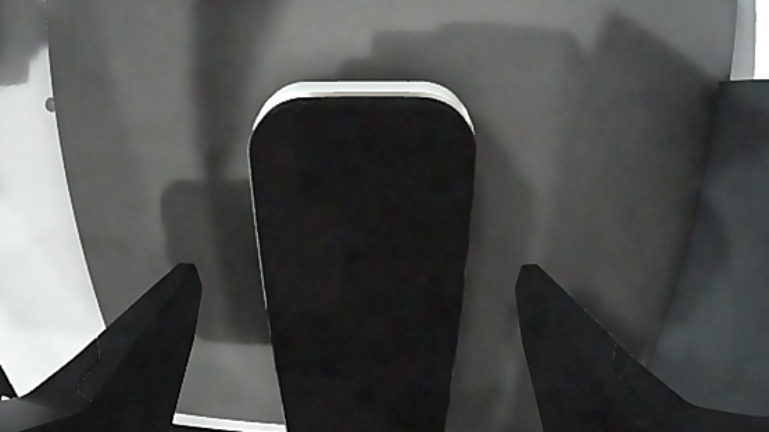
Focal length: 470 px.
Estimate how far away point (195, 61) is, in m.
0.132
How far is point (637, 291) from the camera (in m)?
0.164
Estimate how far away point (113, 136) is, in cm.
14.1
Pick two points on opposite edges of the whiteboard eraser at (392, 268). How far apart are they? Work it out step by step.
Actual span ≈ 5.6 cm
Opposite edges: (259, 268), (466, 268)
Span in the image = 466 - 259 = 207 px
